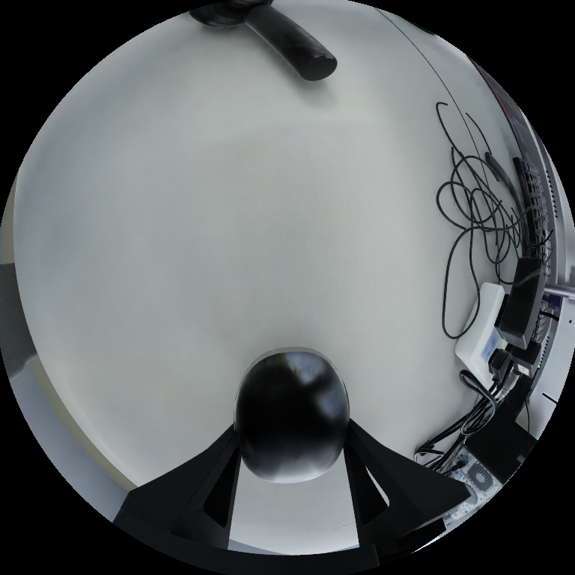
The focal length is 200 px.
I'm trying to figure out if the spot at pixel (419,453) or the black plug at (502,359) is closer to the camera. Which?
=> black plug at (502,359)
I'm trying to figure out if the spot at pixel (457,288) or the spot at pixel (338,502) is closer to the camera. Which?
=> spot at pixel (457,288)
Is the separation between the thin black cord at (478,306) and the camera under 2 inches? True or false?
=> false
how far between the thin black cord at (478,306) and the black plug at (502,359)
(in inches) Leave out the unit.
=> 3.0
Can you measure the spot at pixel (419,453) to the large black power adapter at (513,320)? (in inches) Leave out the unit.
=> 8.8
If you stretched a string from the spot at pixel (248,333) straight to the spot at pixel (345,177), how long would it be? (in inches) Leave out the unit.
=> 4.8
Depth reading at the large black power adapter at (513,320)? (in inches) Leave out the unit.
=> 4.1
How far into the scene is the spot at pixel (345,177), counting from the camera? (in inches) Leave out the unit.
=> 4.6
